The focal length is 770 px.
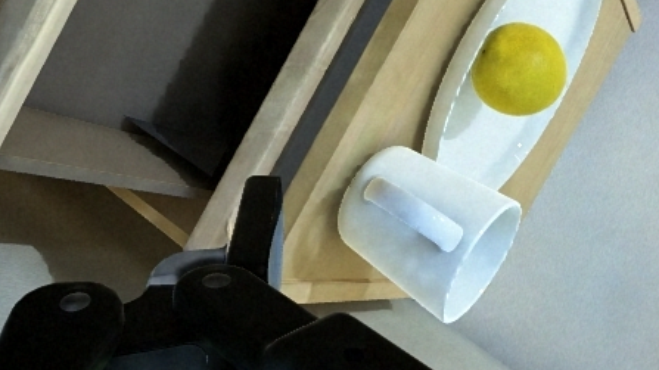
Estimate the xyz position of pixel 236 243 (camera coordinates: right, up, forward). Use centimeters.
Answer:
(-1.5, -0.9, 12.7)

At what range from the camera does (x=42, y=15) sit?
1.119 feet

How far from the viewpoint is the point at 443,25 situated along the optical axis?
0.52 m

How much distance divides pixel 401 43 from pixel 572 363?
779 mm

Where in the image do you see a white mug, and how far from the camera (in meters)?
[445,236], 0.444 meters

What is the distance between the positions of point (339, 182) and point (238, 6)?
0.19m

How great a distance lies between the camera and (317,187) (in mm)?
498

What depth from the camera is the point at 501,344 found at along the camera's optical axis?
3.820ft

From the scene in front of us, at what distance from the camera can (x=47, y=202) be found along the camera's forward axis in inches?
30.92

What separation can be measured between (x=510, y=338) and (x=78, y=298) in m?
1.12

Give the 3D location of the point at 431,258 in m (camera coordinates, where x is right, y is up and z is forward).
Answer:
(0.063, -0.045, 0.478)

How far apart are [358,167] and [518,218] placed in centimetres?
11.3

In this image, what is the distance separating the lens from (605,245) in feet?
3.65

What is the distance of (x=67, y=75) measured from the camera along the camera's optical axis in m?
0.52

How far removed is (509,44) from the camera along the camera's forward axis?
1.725 ft

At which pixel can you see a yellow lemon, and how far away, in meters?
(531,74), 0.523 meters
